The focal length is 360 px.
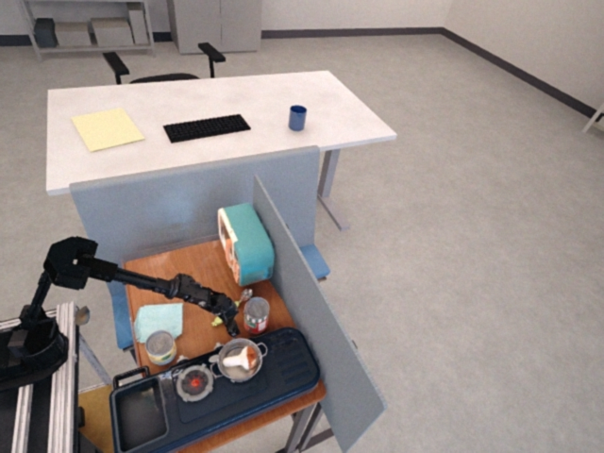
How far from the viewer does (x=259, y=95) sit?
1.871 m

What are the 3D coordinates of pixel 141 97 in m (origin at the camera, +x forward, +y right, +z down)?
(1.709, -0.775, -0.620)

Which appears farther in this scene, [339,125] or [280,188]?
[339,125]

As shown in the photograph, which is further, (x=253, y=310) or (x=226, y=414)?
(x=253, y=310)

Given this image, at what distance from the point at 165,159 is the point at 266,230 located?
24.20 inches

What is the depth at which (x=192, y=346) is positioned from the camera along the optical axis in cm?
92.9

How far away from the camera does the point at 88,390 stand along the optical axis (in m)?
1.313

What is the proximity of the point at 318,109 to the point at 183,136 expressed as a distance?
717mm

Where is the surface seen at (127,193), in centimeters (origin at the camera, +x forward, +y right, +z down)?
(104.9, -51.4, -9.6)

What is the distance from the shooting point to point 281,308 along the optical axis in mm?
1042

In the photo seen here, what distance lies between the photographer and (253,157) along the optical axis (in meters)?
1.178

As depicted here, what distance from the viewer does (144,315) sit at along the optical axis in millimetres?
965

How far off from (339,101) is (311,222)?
851 millimetres

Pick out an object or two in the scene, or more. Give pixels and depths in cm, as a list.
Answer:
- silver metal pot (234,375): 83.5 cm
- keyboard (224,122): 161.6 cm

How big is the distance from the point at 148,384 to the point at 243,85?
5.200 feet

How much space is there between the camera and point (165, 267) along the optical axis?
1090 mm

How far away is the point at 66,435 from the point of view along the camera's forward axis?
2.489 ft

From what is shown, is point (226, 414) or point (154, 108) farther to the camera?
point (154, 108)
